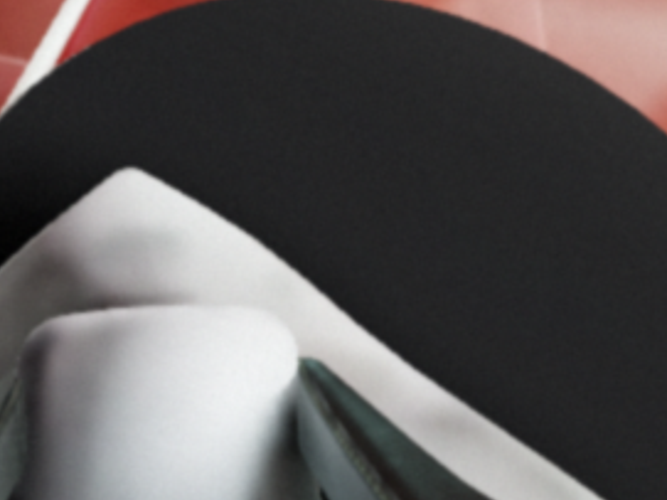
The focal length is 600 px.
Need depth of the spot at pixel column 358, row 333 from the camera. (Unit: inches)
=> The camera is 5.7in from the spot at pixel column 358, row 333.
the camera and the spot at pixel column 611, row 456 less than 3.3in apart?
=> No
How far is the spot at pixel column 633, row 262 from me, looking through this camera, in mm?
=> Depth: 191mm.
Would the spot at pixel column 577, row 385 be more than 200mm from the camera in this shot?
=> No
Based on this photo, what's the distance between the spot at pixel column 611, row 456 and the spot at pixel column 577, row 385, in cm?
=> 1.5cm or so.
